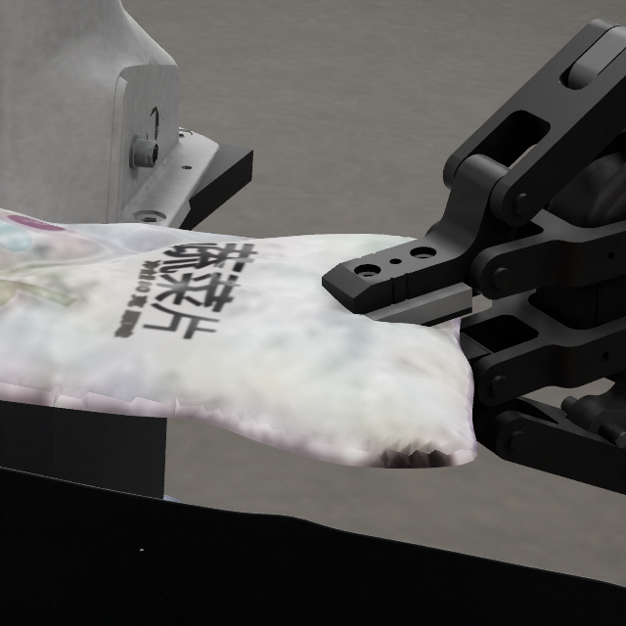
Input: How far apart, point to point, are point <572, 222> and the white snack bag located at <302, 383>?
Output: 0.094 m or so.
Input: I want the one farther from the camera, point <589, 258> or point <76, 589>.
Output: Point <76, 589> is the more distant one.
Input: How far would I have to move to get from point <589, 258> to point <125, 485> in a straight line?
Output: I'd say 0.592 m.
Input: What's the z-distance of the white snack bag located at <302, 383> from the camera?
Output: Around 0.420 m.
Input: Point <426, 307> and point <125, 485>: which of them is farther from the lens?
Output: It would be point <125, 485>.
